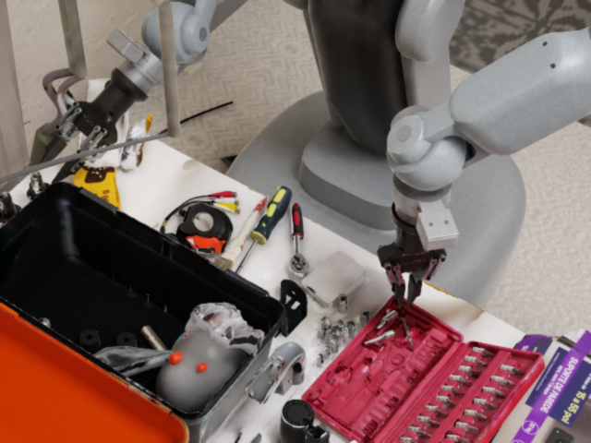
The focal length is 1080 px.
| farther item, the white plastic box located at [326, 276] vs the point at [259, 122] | point at [259, 122] |
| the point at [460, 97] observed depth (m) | 1.28 |
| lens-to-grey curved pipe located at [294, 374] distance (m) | 1.51 |
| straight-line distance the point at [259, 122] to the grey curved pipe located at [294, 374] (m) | 1.16 |
